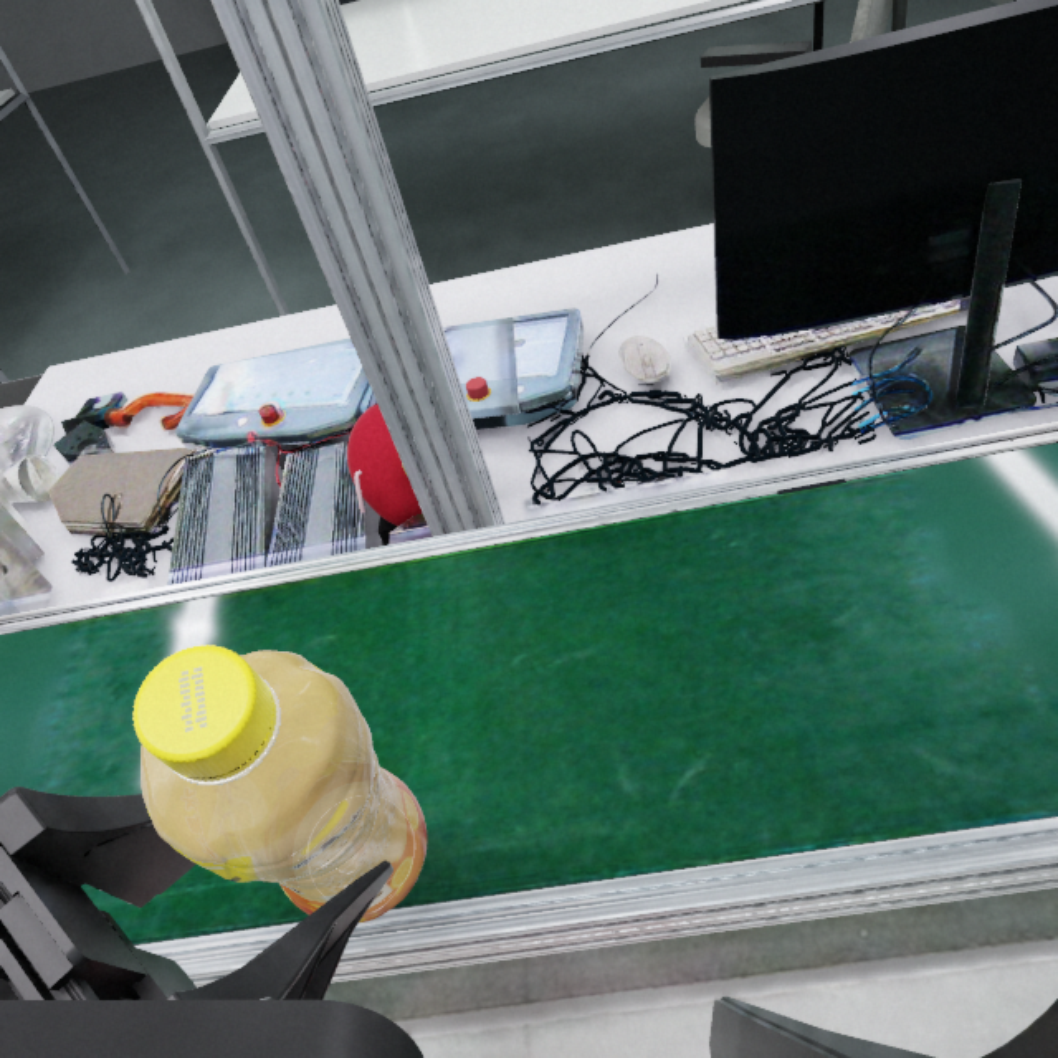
Q1. Is the mouse at pixel (640, 362)'s width bigger than 20 cm?
A1. no

Q2. distance from camera to the bottle at pixel (326, 819)?
A2. 24.4 cm

